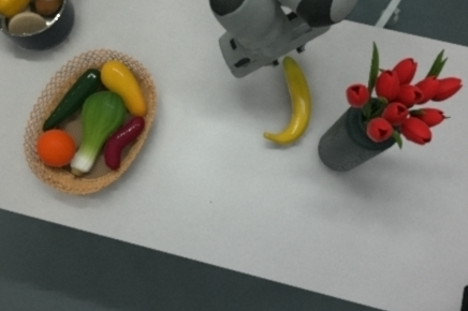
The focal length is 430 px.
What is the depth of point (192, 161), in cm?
89.4
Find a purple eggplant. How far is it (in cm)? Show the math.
Location: (122, 139)
Edge pixels: (105, 164), (138, 115)
Size in pixels = sqrt((138 - 105)**2 + (164 - 115)**2) = 59 px
True size ~ 12.0 cm
Depth = focal length * true size / size in pixels = 430 * 12.0 / 59 = 87.5 cm
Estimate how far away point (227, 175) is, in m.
0.887
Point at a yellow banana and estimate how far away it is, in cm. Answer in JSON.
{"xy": [300, 127], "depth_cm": 86.8}
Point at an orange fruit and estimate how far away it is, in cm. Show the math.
Location: (64, 148)
Edge pixels: (36, 147), (75, 147)
Size in pixels = 75 - 36 = 39 px
True size ~ 7.3 cm
Depth = focal length * true size / size in pixels = 430 * 7.3 / 39 = 80.5 cm
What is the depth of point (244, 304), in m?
1.550
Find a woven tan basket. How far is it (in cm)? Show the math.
Location: (66, 179)
Edge pixels: (41, 94), (139, 149)
Size in pixels = sqrt((139 - 41)**2 + (149 - 94)**2) = 112 px
True size ~ 22.8 cm
Depth = focal length * true size / size in pixels = 430 * 22.8 / 112 = 87.5 cm
